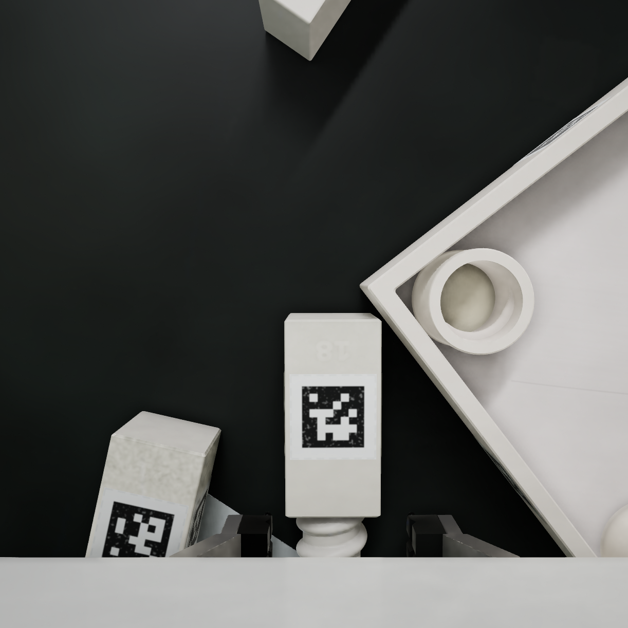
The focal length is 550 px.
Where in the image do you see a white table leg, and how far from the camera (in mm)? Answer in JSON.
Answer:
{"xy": [320, 350], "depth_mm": 168}

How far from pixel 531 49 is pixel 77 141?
0.163m

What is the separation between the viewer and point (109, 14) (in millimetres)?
190

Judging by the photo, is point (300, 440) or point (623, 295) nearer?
point (300, 440)

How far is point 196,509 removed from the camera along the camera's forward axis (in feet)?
0.581

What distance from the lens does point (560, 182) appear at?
188 millimetres

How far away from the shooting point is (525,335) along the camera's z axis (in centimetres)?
19.1

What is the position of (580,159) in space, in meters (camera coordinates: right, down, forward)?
(0.092, -0.053, 0.187)

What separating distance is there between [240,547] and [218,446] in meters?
0.042

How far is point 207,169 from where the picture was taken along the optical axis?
19.4 centimetres

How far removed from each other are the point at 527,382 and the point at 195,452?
11.6cm

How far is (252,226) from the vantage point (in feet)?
0.641

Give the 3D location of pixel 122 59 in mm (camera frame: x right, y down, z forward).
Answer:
(-67, -89, 191)

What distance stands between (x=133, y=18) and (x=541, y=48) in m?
0.144

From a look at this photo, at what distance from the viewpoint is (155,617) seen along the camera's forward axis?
110 millimetres

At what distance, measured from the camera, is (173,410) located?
0.200 m

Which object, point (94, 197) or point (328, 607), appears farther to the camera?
point (94, 197)

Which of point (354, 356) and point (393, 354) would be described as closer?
point (354, 356)
